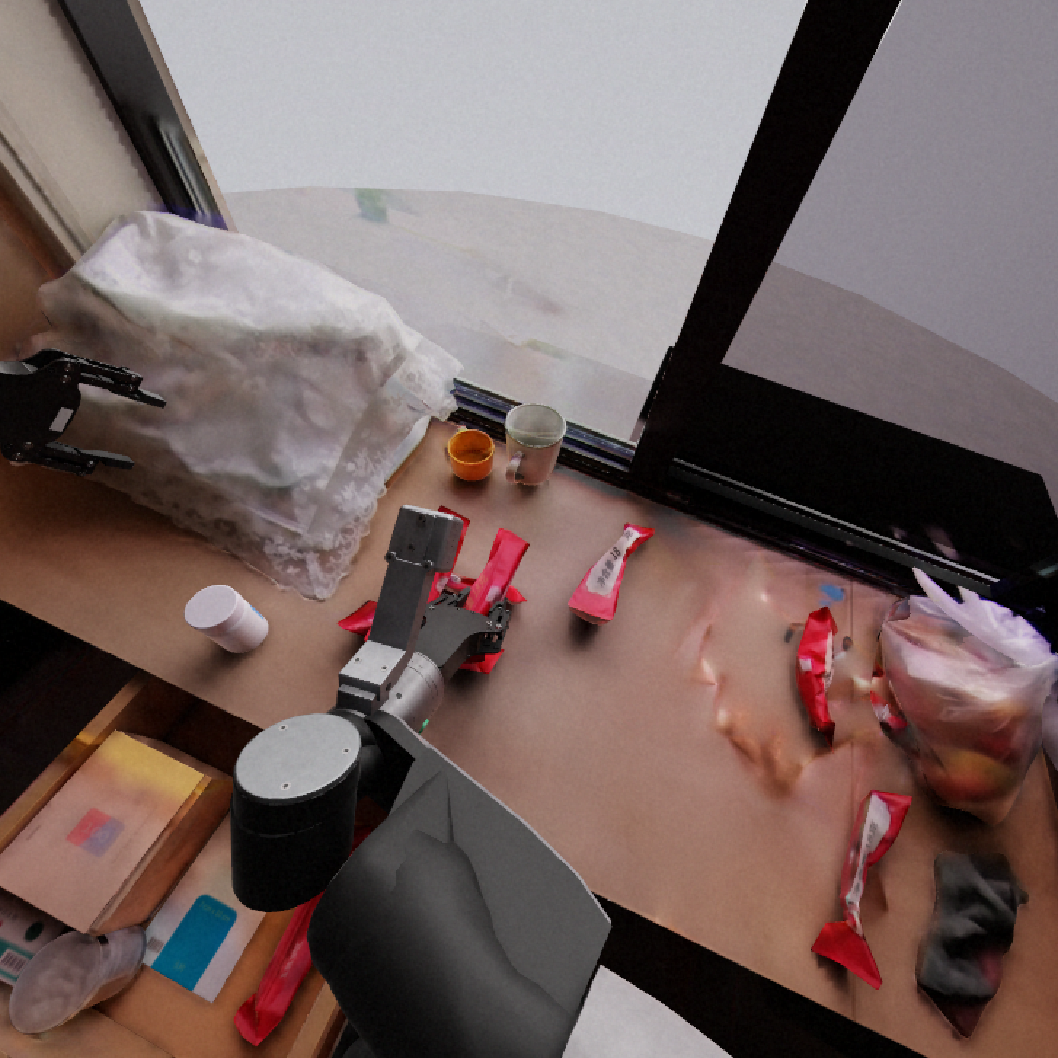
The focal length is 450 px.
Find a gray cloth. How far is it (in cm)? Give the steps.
Position in the image: (964, 961)
Opposite edges: (922, 934), (1008, 950)
Span in the image = sqrt((1008 - 922)**2 + (950 - 934)**2) = 87 px
Real span ~ 8.9 cm
Depth = focal length * real span / span in the image = 450 * 8.9 / 87 = 46.0 cm
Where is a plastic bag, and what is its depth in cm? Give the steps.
Position in the image: (936, 678)
Opposite edges: (950, 807), (1028, 621)
Span in the image = sqrt((1028 - 950)**2 + (807 - 621)**2) = 202 px
Real span ~ 22.2 cm
Depth = focal length * real span / span in the image = 450 * 22.2 / 202 = 49.5 cm
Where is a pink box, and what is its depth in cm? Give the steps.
Position in the image: (122, 808)
Opposite edges: (58, 792), (179, 877)
Span in the image = sqrt((179 - 58)**2 + (877 - 792)**2) = 148 px
Real span ~ 14.8 cm
Depth = focal length * real span / span in the image = 450 * 14.8 / 148 = 45.0 cm
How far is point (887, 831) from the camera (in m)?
0.462
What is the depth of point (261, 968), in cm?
45.9
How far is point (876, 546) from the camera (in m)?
0.671
